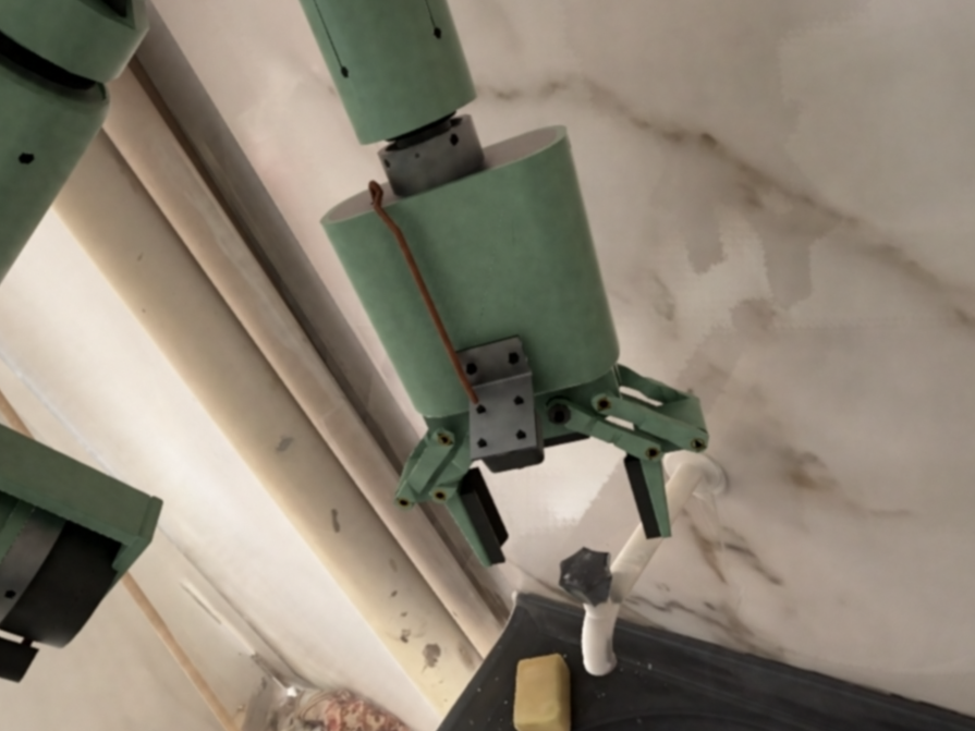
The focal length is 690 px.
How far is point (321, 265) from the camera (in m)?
0.559
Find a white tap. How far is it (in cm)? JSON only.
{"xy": [599, 638], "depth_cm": 38.7}
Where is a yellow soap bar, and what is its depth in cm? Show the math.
Location: (531, 706)
Opposite edges: (515, 697), (569, 696)
Size in pixels = sqrt((569 - 515)^2 + (697 - 696)^2) = 54 px
True size ≈ 5.1 cm
Distance from the camera = focal length * true size / size in pixels = 690 * 5.1 / 54 = 65.2 cm
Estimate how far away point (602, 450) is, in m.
0.508
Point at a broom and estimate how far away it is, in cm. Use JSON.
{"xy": [210, 699], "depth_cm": 150.8}
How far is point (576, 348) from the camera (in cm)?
27.6
